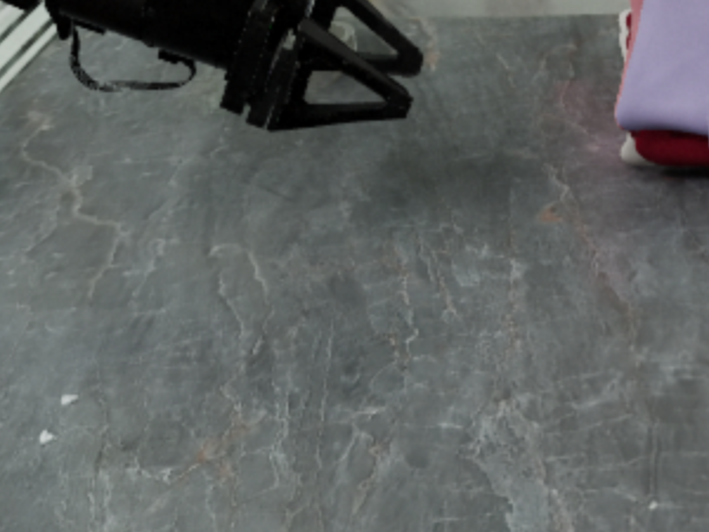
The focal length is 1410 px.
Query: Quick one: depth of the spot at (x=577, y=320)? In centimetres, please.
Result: 74.0 centimeters
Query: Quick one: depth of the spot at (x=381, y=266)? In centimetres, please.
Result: 80.8 centimeters
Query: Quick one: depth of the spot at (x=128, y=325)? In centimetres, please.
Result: 79.4 centimeters
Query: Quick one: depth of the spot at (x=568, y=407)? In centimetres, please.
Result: 68.4 centimeters
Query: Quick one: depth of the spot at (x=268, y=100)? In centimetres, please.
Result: 78.6 centimeters
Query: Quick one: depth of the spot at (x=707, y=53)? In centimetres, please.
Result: 84.2 centimeters
